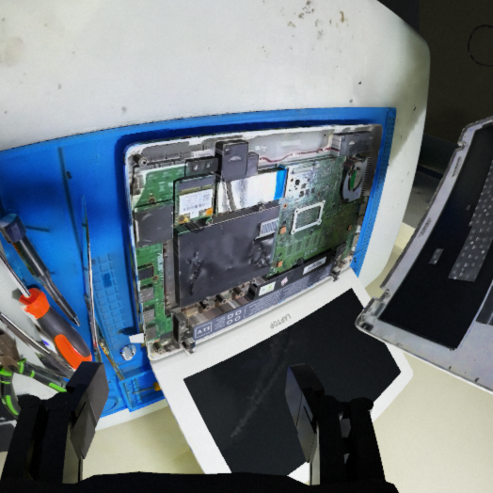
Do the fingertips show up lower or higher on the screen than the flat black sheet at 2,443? higher
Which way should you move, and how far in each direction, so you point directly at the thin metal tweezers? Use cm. 7.5 to the left / 4.0 up
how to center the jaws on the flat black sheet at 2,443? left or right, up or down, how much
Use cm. 22.5 to the left / 21.3 down
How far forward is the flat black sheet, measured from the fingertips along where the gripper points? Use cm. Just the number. 9.6
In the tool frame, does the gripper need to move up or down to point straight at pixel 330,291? down
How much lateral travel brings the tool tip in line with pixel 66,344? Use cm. 9.5 to the left
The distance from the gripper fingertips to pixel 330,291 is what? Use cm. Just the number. 30.9
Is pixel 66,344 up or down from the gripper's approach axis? down
